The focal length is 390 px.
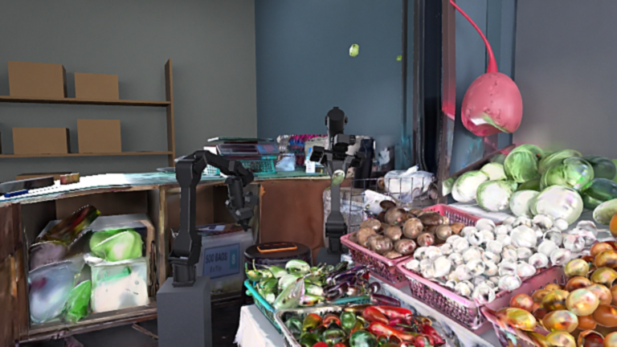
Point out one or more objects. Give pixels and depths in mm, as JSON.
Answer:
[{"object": "hanging pinkish-red dome", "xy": [494, 93], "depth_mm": 1426}, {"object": "orange cased mobile phone", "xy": [274, 247], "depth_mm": 1719}, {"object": "pale green plastic bag", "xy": [126, 246], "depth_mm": 1770}]

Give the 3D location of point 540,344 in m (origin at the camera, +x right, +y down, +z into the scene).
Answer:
(0.416, 0.308, 0.707)

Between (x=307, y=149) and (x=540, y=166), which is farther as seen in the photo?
(x=307, y=149)

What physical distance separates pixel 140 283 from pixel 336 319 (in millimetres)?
1130

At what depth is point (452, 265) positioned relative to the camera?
1.006 metres

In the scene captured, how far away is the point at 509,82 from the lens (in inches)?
56.43

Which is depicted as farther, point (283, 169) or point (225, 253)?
point (283, 169)

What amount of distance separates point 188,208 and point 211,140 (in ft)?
3.213

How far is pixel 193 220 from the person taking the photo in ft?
4.229

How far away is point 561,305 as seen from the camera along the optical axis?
74.1 cm

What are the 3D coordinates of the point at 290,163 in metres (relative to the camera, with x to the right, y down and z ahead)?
(-0.117, -0.065, 2.543)

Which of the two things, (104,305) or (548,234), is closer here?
(548,234)

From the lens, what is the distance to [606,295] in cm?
72.8

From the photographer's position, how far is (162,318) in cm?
121.8

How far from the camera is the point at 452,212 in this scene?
1477mm

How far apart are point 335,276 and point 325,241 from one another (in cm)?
84.3

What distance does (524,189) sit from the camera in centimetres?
134.3

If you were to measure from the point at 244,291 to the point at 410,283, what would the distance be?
943 mm
